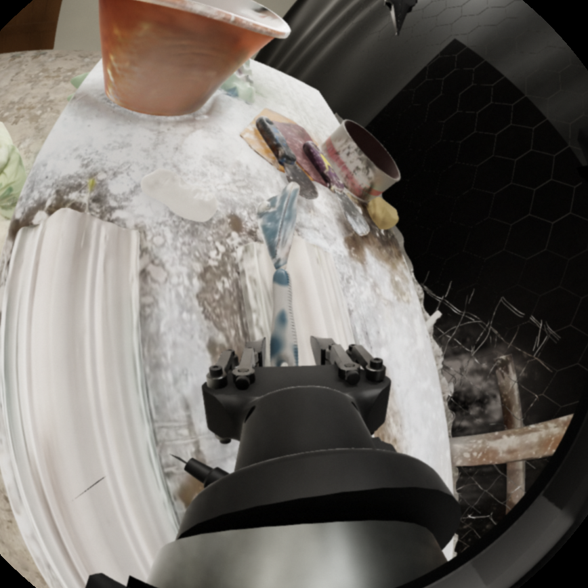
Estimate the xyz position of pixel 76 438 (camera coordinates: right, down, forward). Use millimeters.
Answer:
(-141, 96, 111)

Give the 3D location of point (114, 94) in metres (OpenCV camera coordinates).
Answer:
(-0.242, -0.277, 0.226)

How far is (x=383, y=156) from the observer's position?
0.55 metres

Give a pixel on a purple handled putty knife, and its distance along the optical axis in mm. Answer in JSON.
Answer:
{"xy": [352, 211], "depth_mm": 434}

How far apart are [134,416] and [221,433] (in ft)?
0.31

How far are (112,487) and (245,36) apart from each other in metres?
0.44

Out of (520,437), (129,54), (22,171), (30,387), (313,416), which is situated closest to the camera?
(313,416)

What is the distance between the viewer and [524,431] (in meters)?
0.30

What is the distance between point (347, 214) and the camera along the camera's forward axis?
412 mm

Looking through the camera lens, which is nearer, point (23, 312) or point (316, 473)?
point (316, 473)

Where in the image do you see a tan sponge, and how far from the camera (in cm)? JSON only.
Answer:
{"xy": [385, 215], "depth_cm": 47.3}

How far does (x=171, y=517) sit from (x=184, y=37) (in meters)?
0.44

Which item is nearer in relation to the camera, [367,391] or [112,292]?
[367,391]

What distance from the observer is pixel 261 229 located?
11.34 inches

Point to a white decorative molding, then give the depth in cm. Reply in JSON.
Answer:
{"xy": [60, 386], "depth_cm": 11.5}

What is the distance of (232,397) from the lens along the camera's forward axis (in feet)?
0.35

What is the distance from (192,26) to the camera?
0.15m

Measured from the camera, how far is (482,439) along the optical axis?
1.216 feet

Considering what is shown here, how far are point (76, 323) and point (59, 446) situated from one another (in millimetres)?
87

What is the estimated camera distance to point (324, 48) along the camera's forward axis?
44.76 inches

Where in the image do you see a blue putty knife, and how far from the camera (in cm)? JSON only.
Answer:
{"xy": [274, 217], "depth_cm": 28.7}
